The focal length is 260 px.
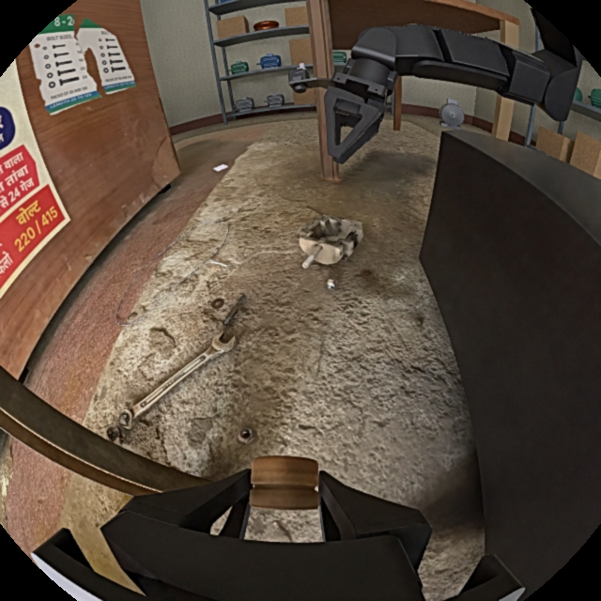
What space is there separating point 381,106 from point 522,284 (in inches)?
9.68

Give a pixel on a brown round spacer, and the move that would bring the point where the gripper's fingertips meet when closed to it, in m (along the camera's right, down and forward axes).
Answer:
(278, 485), offset (-0.002, -0.011, -0.017)

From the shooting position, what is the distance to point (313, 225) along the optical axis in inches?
18.65

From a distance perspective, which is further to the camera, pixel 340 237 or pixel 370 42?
pixel 340 237

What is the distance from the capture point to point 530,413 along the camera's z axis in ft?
0.404

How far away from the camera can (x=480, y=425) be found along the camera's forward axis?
189 millimetres

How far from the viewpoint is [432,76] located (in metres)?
0.224

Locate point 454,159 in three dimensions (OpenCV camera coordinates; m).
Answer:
(0.176, -0.162, 0.228)

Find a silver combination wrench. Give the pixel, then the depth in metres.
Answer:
(215,350), 0.347 metres

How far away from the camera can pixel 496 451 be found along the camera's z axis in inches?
6.04

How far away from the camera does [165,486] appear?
14.8 cm

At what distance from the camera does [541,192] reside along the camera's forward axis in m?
0.112

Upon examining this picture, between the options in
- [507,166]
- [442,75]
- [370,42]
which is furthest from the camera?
[442,75]

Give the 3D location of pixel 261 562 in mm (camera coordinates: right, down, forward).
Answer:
(-8, 54, 33)

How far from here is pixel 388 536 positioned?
0.038m

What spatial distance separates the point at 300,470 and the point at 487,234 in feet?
0.786

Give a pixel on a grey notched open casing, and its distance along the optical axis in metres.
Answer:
(339, 231), 0.506 metres

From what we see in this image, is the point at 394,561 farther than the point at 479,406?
No

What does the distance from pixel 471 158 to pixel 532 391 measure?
0.720 feet

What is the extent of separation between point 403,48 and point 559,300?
12.80 inches
